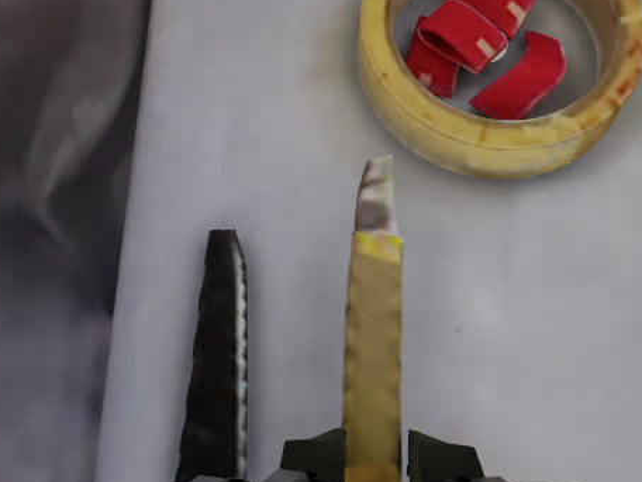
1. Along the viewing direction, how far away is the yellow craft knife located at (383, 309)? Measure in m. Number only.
0.235
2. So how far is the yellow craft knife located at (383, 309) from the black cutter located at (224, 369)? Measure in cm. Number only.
5.7
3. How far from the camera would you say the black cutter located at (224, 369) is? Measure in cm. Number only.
26.6
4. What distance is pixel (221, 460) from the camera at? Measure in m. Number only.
0.256
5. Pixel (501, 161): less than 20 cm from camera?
no
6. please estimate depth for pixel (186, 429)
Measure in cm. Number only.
26.0
